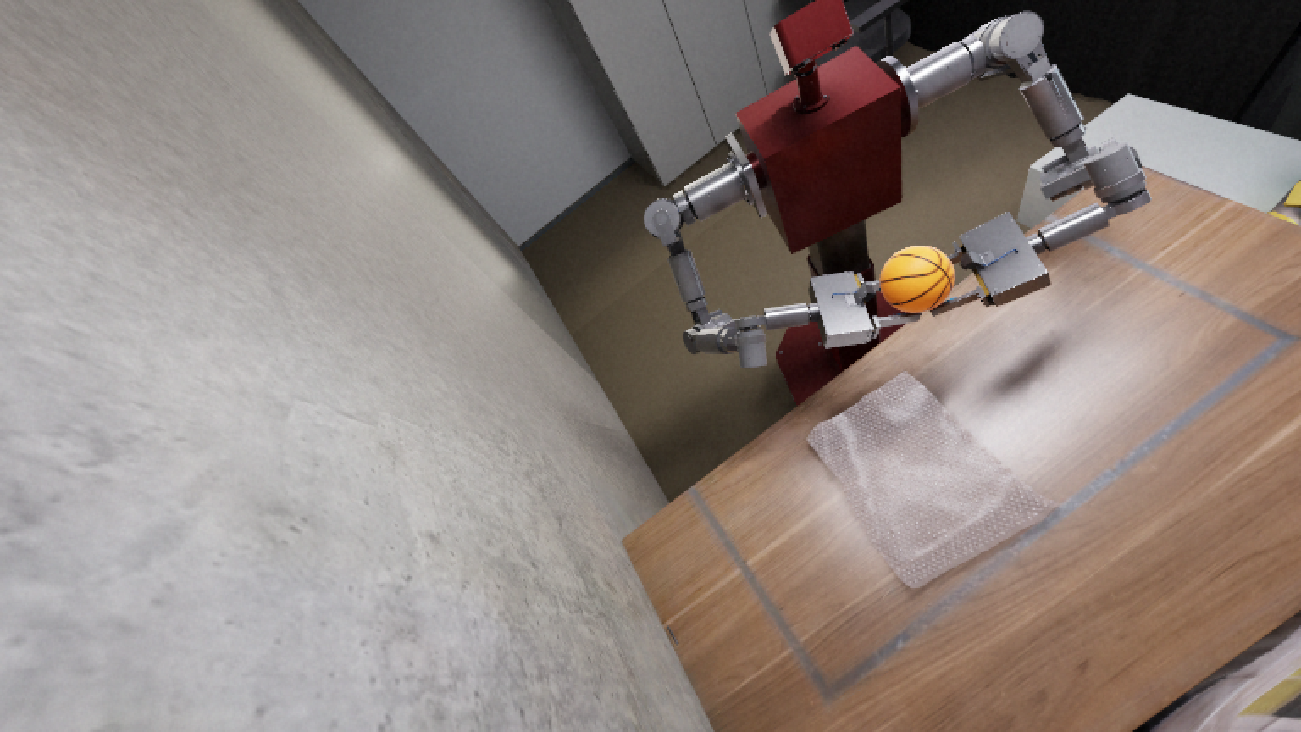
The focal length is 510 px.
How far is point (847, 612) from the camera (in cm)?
99.0
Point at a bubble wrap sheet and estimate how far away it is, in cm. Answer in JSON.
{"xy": [913, 487], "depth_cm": 104.4}
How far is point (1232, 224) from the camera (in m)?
1.033
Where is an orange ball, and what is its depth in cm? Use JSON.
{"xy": [924, 287], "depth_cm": 87.0}
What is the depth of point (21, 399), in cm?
33.6
